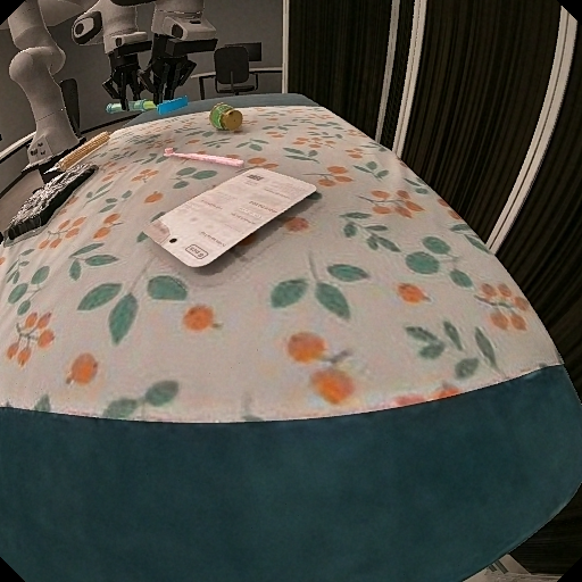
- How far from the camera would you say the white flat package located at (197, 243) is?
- 221 millimetres
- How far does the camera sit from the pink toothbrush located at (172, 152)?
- 410 millimetres
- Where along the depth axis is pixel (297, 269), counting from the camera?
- 220 millimetres
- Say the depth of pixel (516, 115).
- 378 millimetres
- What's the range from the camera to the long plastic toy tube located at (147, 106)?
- 458 millimetres
